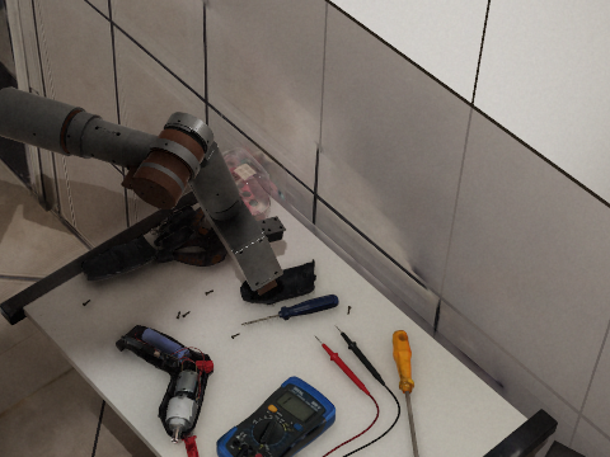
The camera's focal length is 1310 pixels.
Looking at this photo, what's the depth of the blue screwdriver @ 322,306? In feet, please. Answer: 5.7
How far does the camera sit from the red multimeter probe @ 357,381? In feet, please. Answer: 5.5
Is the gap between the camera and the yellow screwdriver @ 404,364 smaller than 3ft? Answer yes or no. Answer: No.
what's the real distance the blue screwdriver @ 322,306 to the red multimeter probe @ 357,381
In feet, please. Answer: 0.4
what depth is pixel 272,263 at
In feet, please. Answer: 5.2
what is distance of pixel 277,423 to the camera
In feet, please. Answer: 5.2
